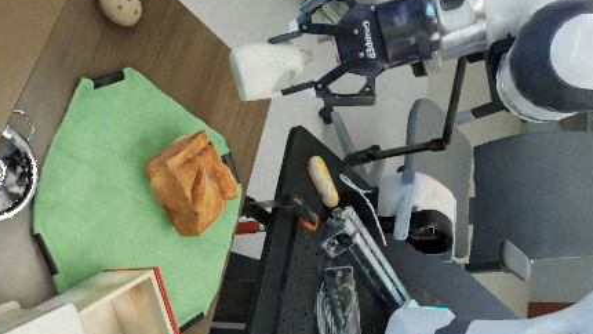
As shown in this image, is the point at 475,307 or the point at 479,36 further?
the point at 475,307

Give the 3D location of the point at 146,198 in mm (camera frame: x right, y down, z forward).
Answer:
(-189, 39, 717)

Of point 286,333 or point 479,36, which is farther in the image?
point 286,333

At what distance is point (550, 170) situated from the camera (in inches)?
81.19

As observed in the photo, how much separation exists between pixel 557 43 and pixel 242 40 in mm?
1600

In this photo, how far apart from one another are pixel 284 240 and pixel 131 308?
334mm

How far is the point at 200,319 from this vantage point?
75.4cm

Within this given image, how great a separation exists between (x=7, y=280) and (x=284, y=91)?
358mm

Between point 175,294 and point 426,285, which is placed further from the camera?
point 426,285

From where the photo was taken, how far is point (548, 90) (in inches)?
19.98

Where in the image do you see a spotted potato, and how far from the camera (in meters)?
(127, 8), 0.700 meters

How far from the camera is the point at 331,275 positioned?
3.086 ft

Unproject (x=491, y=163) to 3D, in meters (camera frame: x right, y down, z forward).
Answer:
(0.738, -0.011, 2.220)

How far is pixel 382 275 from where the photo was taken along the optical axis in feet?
3.41

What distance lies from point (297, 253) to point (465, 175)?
4.621 feet

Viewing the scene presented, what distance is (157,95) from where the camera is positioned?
75.7cm

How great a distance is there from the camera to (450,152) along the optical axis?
2088mm

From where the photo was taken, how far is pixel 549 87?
505 millimetres

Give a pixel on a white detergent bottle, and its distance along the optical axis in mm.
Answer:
(257, 76), 644 mm
